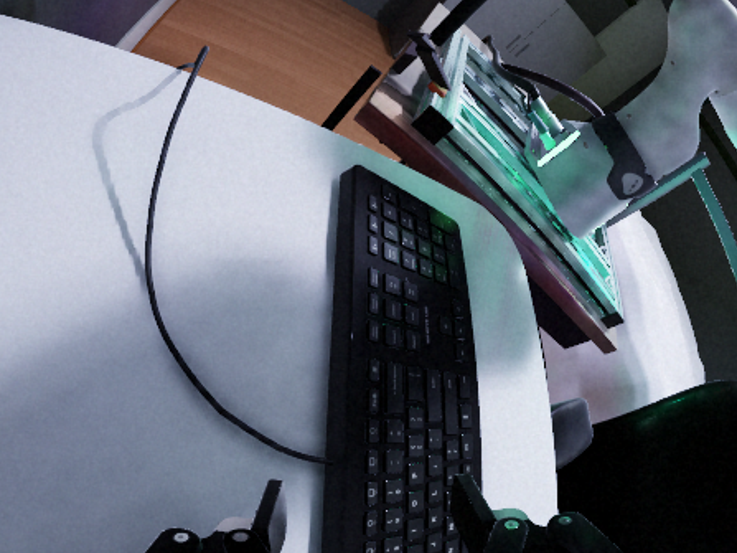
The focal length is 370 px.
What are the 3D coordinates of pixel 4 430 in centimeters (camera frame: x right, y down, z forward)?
(-16.8, 8.1, 10.0)

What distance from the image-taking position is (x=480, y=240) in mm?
393

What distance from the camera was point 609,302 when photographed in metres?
0.52

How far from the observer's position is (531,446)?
31.8 cm

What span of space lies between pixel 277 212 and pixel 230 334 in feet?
0.31

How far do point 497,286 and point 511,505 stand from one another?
0.23 meters

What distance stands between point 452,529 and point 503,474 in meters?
0.09

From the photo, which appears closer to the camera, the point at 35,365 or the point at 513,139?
the point at 35,365

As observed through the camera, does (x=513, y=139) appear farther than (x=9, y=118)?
Yes

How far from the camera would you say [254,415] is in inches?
7.34

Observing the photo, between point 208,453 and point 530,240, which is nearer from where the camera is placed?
point 208,453

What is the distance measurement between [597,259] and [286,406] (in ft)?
1.90

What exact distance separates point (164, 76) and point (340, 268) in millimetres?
205

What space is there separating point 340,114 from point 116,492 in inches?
19.04

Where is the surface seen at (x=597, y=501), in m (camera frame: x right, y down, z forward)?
(0.479, 0.483, 0.567)

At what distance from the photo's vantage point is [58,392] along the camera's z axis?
0.414 feet

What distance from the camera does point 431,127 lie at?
1.273ft

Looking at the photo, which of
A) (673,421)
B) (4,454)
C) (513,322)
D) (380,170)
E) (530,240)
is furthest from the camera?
(673,421)

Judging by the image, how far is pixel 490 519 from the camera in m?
0.10

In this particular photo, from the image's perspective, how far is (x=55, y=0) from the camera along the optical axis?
0.36 m

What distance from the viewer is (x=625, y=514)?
0.51 meters

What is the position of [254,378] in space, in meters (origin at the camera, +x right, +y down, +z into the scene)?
(-0.063, 0.059, 0.195)

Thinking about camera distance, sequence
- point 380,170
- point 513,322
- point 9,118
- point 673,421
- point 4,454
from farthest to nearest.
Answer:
1. point 673,421
2. point 513,322
3. point 380,170
4. point 9,118
5. point 4,454
